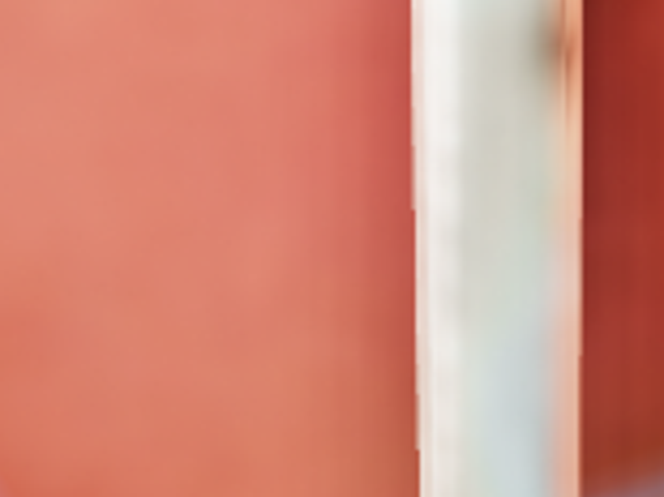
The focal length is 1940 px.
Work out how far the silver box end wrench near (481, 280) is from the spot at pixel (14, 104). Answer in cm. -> It comes to 3.0 cm.
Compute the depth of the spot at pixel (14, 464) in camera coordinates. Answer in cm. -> I'd estimate 12.2 cm.
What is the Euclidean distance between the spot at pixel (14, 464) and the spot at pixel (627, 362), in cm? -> My estimate is 3.9 cm.
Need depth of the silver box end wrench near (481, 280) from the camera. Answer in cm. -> Close to 10.3 cm.
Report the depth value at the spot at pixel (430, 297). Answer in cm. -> Looks like 10.4 cm.
